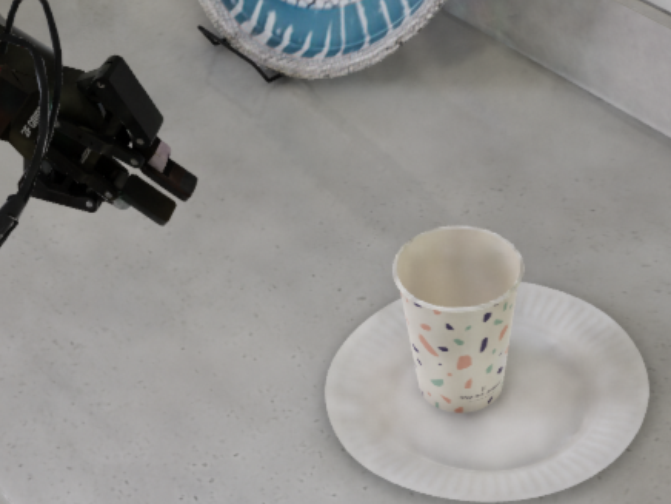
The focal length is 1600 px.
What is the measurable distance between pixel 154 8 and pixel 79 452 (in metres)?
0.597

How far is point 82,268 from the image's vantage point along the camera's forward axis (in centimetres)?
128.8

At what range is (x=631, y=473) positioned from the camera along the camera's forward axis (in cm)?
108.2

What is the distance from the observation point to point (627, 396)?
1116 mm

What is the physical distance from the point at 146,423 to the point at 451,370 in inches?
8.83

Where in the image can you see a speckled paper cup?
(465, 353)

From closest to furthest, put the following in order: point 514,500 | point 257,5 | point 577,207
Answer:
1. point 514,500
2. point 577,207
3. point 257,5

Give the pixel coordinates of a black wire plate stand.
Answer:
[200, 28]

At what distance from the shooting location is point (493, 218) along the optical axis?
1.302 metres

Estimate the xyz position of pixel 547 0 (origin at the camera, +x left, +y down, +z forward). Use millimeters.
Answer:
(-187, -222, 1419)

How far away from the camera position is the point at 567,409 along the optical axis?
112.9 cm

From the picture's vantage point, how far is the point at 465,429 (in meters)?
1.121

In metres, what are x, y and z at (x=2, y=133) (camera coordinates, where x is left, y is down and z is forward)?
(0.222, -0.079, 1.070)

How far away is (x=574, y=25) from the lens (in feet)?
4.604

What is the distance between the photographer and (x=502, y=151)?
137.0cm

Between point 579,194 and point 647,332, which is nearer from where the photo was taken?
point 647,332

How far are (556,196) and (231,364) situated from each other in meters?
0.315

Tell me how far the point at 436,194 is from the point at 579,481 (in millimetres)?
347

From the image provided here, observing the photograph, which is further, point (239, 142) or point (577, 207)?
point (239, 142)

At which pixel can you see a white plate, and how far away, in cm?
[560,389], 114.4 cm
